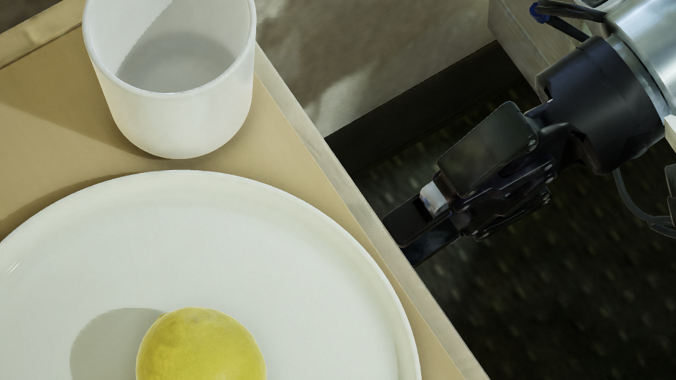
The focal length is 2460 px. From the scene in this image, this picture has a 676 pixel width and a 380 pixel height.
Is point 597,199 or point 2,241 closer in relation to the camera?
point 2,241

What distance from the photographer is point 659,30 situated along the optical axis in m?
1.456

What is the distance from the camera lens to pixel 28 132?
1.397 metres

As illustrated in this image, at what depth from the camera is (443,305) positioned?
2.120 meters

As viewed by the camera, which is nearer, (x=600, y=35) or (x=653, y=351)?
(x=600, y=35)

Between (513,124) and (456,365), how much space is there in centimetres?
15.0

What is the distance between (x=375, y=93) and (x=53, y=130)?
2.240 ft

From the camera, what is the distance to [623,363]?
2.097m

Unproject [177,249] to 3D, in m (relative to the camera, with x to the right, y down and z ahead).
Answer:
(-0.089, 0.033, 1.359)

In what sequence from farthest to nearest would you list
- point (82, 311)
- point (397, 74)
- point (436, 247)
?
1. point (397, 74)
2. point (436, 247)
3. point (82, 311)

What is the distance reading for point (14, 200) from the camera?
138.0 centimetres

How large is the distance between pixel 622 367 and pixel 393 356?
0.796m

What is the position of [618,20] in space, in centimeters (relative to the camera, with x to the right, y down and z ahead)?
(16.7, -10.2, 147.1)

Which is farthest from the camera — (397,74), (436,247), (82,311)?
(397,74)

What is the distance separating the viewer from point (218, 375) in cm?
126.1

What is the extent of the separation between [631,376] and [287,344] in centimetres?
80.9

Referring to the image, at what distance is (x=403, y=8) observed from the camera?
76.57 inches

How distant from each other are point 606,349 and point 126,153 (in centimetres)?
80.8

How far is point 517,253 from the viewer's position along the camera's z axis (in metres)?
2.138

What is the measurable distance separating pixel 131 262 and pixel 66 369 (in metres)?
0.070

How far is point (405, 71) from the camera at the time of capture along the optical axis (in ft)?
6.723

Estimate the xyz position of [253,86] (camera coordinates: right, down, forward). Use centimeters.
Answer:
(-4.8, -5.9, 140.8)
